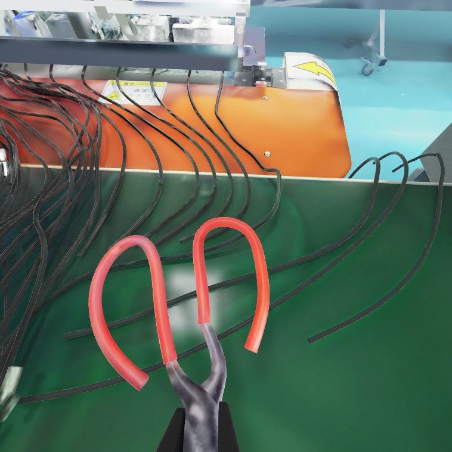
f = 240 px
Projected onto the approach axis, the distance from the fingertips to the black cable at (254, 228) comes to 11.0 cm.
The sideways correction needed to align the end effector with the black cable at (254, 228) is 3.2 cm to the right.
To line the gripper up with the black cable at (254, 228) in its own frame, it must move 3.2 cm up.
